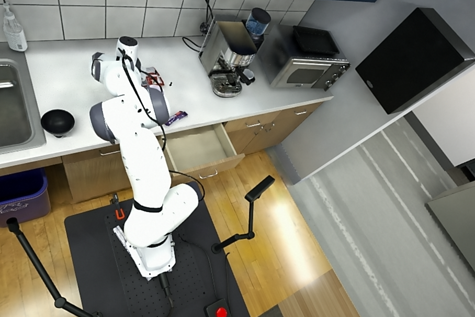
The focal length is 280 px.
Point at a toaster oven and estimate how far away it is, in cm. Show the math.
Location: (293, 61)
Edges: (256, 55), (347, 60)
Span in pixels = sqrt((347 - 256)**2 + (60 - 55)**2) = 91 px
True span ~ 58.0 cm
Distance = focal length * true span / span in pixels = 280 * 58.0 / 91 = 178.5 cm
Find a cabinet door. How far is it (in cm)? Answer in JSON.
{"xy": [102, 181], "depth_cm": 171.8}
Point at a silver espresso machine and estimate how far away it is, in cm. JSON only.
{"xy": [228, 38], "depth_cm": 144.4}
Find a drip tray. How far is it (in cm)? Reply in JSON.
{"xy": [219, 84], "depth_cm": 163.5}
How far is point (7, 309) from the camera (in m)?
1.537
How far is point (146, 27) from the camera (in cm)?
159.6
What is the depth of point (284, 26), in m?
1.739
